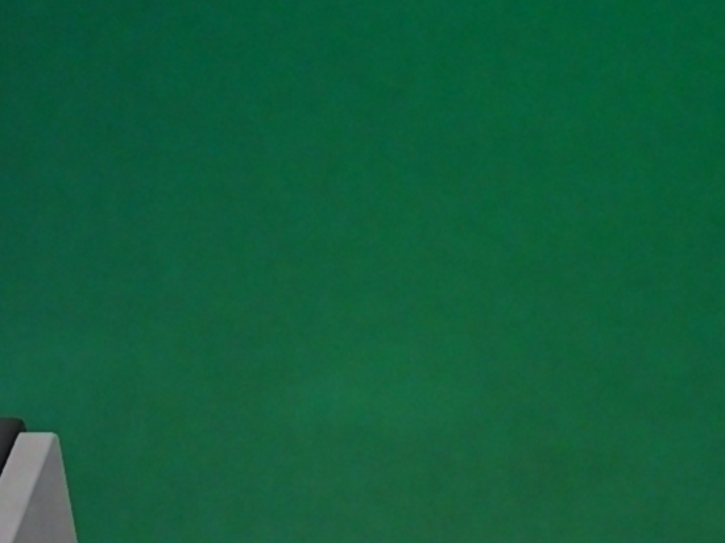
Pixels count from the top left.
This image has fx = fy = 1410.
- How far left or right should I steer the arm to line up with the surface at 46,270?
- 11.4 centimetres to the left
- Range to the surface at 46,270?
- about 39.7 centimetres
